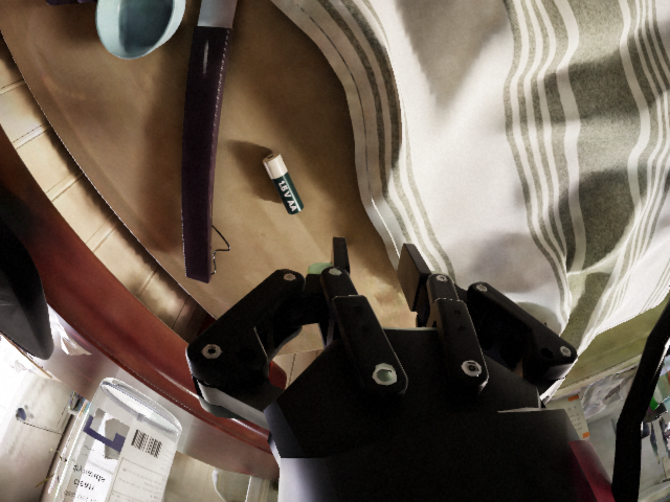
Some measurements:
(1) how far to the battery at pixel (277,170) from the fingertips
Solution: 9.7 centimetres
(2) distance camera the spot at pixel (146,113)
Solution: 20.1 centimetres
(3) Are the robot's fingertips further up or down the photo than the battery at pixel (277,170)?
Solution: down
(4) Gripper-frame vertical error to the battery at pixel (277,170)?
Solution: up by 3.5 centimetres
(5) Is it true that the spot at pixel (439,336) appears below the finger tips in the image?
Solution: yes
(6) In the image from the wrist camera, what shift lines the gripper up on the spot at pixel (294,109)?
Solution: left by 4.7 centimetres; up by 8.0 centimetres
